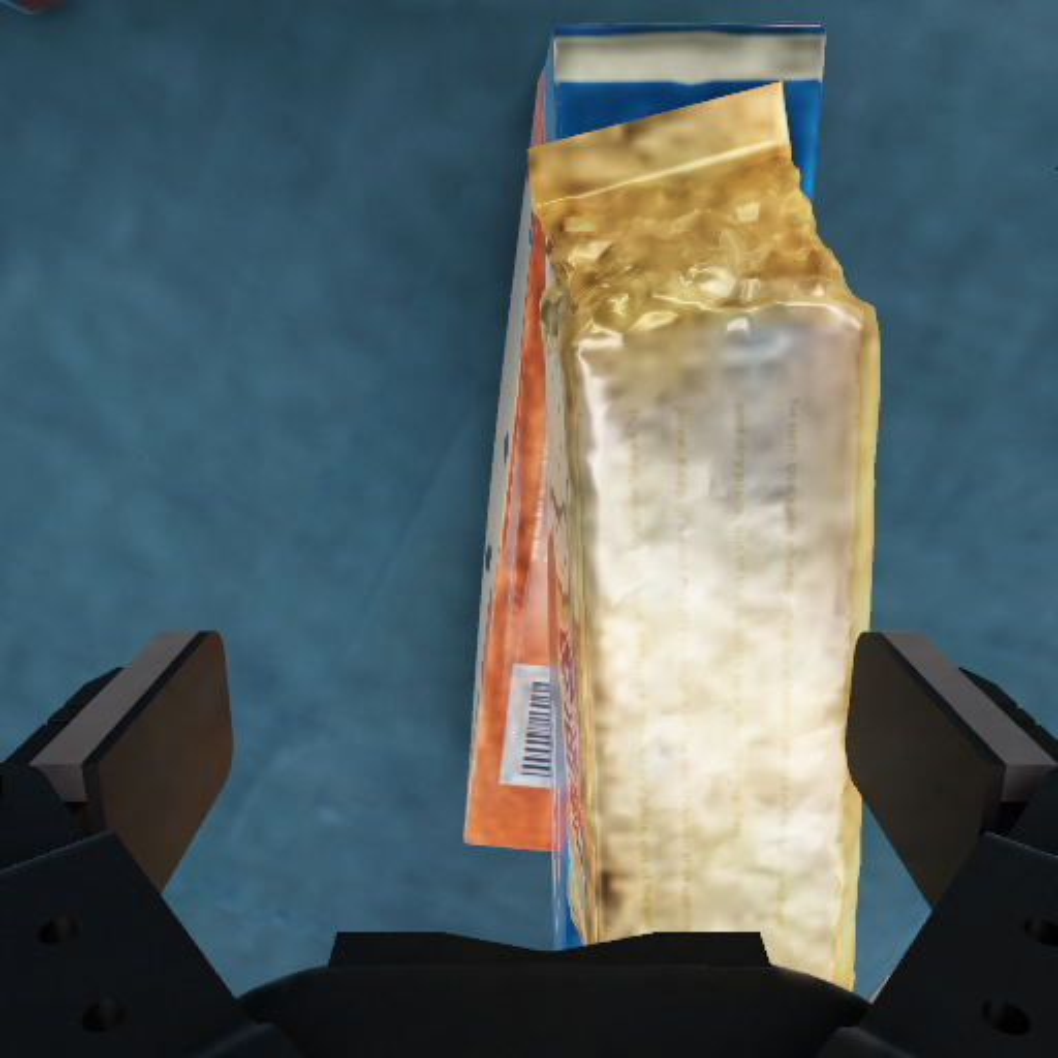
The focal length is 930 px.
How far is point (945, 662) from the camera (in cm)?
11.2
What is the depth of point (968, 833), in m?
0.094
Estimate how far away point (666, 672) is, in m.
0.172
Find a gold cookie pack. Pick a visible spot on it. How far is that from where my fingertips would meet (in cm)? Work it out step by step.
Where the fingertips would meet: at (538, 676), depth ≈ 13.4 cm
Gold cookie pack: at (668, 377), depth ≈ 15.6 cm
Forward = object depth - fingertip depth = 15.6 - 13.4 = 2.2 cm
Right of the fingertips ≈ 2.2 cm
Down from the fingertips ≈ -4.7 cm
Distance = √(forward² + right² + down²) = √(2.2² + 2.2² + (-4.7)²) = 5.6 cm
